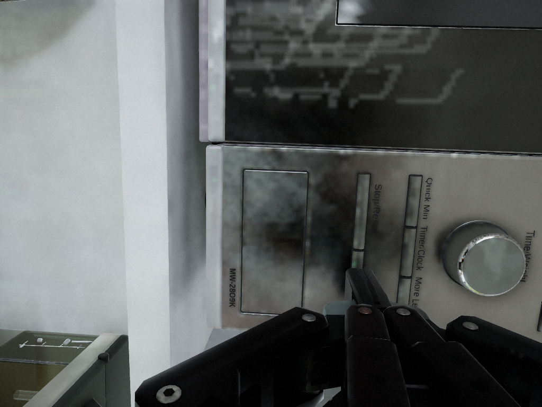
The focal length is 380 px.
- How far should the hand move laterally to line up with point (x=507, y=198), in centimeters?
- Right 6.2 cm.
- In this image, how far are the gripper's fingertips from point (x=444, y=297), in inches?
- 1.6 in.
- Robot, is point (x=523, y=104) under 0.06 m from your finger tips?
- No.
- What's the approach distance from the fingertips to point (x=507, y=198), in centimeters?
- 0.9 cm.
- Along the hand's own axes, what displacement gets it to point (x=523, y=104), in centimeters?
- Right 6.4 cm; up 7.7 cm; forward 1.0 cm.
